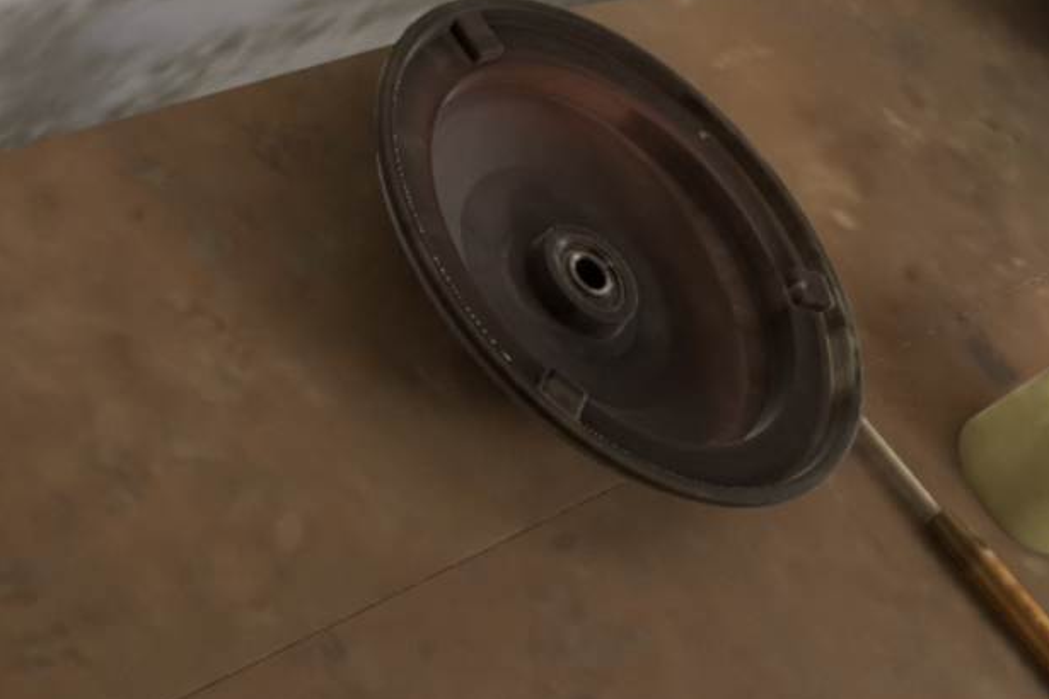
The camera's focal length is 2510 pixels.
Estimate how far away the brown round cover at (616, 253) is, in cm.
90.5
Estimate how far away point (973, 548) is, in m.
0.985
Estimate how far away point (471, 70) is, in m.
0.931
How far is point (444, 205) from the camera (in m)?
0.908
